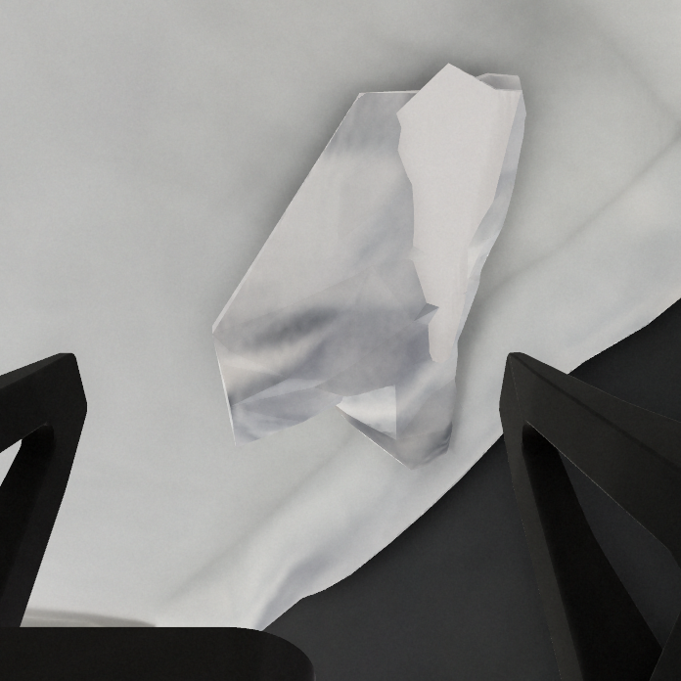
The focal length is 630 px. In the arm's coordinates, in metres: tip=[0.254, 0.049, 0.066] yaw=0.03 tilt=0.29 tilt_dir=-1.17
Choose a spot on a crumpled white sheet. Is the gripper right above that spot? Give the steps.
Crumpled white sheet: pixel (335, 320)
Where the gripper would land: (291, 363)
Offset right in the picture: about 0.009 m
Offset up in the picture: about 0.006 m
Picture right, in the arm's axes = (cos(yaw), sin(yaw)) = (cos(0.03), sin(0.03)) = (1.000, 0.030)
Picture up, in the arm's axes = (-sin(yaw), cos(yaw)) = (-0.030, 1.000)
Move = offset right * picture right + offset up * picture up = 0.009 * (1.000, 0.030) + 0.006 * (-0.030, 1.000) = (0.009, 0.006) m
New position = tip + move = (0.254, 0.049) + (0.009, 0.006) = (0.263, 0.055) m
Length of the move = sqrt(0.009^2 + 0.006^2) = 0.011 m
Lined up (within 0.02 m)? 0.011 < 0.02, so yes
